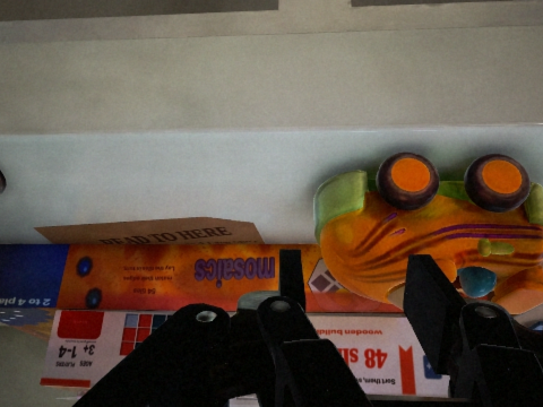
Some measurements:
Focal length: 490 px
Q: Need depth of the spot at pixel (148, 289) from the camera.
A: 0.355 meters
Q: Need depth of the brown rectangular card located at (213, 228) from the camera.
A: 0.341 meters
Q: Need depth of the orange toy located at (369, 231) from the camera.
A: 0.239 meters
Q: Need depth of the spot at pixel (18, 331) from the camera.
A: 0.673 meters
